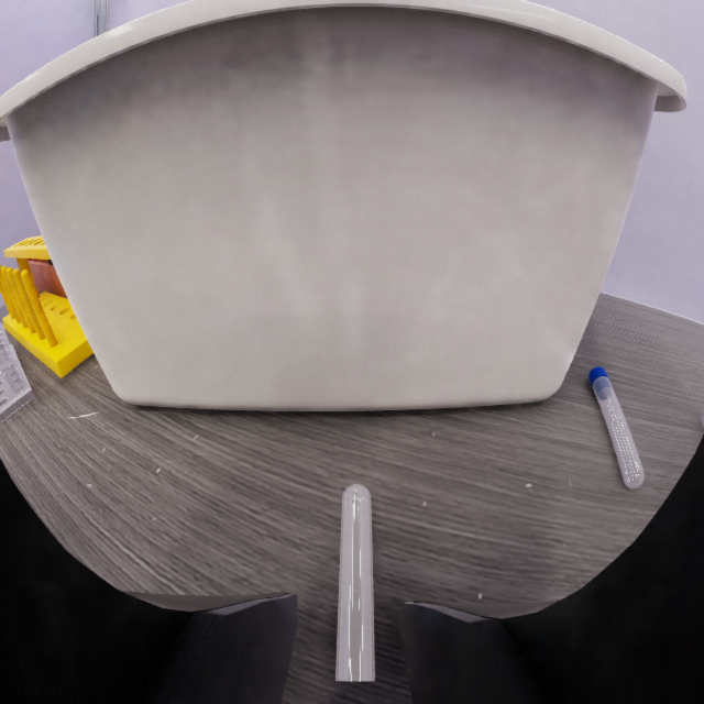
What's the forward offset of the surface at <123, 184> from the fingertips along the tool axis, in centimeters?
It's 3.0 cm.

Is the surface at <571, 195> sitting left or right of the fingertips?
It's right for the surface at <571, 195>.

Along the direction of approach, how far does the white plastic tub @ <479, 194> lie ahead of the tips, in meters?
Roughly 0.036 m.

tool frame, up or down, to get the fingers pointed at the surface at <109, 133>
In the gripper's frame, the vertical direction toward the surface at <109, 133> is up.

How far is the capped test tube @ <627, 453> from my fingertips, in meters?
About 0.148 m from the capped test tube @ <627, 453>.

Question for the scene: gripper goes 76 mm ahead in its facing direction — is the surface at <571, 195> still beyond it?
no

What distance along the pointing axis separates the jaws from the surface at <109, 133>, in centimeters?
The surface at <109, 133>: 1.8 cm.

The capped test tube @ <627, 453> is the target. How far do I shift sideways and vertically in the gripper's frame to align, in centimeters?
The alignment correction needed for the capped test tube @ <627, 453> in gripper coordinates is 13.8 cm to the right and 1.2 cm up.

